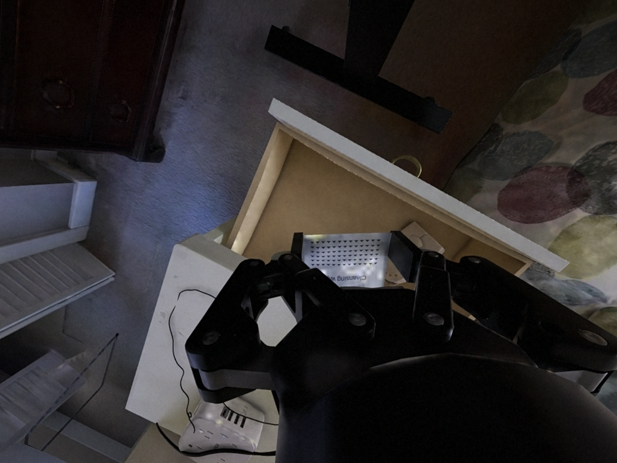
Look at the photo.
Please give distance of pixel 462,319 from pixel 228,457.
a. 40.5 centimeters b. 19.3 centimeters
a
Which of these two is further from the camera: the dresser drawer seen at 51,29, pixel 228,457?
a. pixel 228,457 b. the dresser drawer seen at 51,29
b
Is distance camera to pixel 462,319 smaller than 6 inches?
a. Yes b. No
a
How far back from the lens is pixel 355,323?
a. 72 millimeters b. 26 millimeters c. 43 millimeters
a
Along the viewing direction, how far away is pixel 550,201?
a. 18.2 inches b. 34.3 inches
a
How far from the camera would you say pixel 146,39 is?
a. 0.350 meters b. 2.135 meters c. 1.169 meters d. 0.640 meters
d
